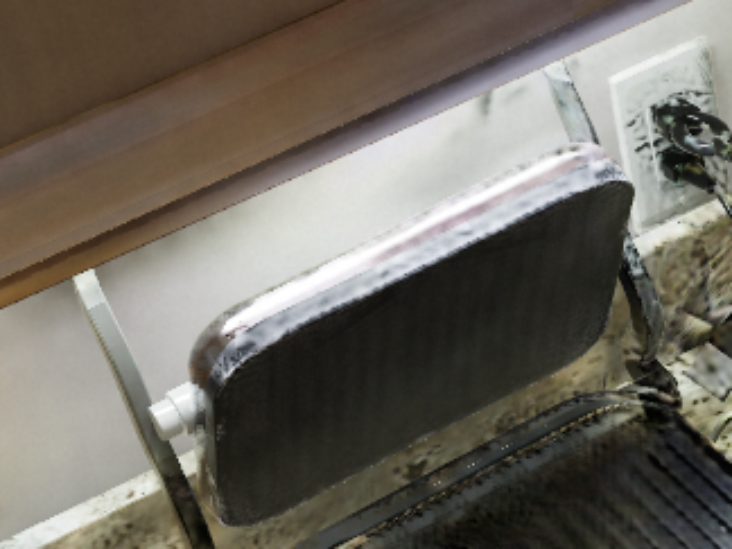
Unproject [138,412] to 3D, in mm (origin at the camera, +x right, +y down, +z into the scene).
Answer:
(-132, 80, 1504)

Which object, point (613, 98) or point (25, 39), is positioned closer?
point (25, 39)

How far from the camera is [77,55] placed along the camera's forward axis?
111.6 cm

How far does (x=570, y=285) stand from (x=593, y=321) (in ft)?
0.220

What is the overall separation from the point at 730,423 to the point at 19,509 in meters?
0.472

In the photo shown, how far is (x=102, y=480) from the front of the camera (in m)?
1.643

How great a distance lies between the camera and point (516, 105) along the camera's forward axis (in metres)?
1.645

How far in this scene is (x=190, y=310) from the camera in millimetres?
1609

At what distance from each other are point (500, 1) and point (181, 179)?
169 millimetres

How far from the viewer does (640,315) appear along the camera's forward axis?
162.0 cm

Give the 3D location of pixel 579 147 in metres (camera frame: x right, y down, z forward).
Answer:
(0.123, -0.073, 1.486)

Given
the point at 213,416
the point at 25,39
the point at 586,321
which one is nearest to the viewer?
the point at 25,39

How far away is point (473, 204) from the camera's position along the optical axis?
1460 mm

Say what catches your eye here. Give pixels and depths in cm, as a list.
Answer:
- power plugs (683, 161): 169.7 cm

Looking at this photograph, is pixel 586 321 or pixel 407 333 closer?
pixel 407 333

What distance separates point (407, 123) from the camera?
1.223m

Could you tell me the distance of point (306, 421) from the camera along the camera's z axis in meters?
1.513

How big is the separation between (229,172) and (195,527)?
40.3 centimetres
